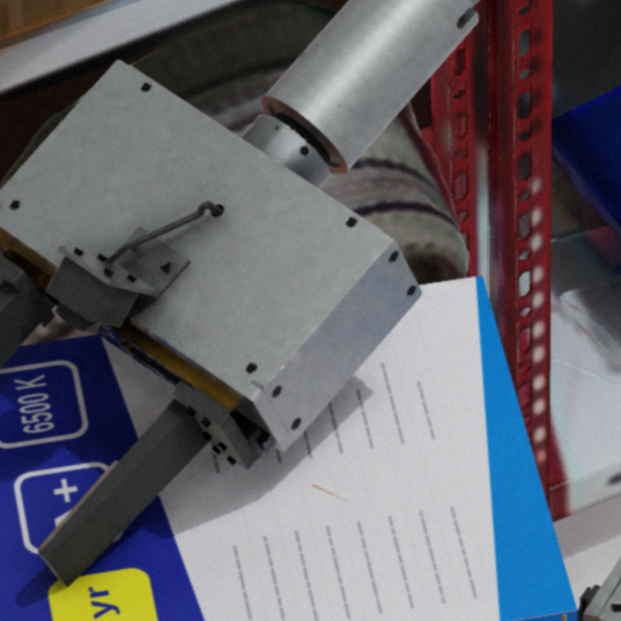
[INFO] 3D dist the point at x=442, y=527 to the point at x=59, y=497: 0.15 m
[INFO] the point at x=275, y=370 camera range: 1.68 m
[INFO] the point at x=59, y=497 distance from lens: 1.73 m
[INFO] distance from the point at x=64, y=510 to the point at x=545, y=561: 0.19 m
[INFO] the point at x=275, y=370 / the point at x=542, y=592 distance: 0.13 m
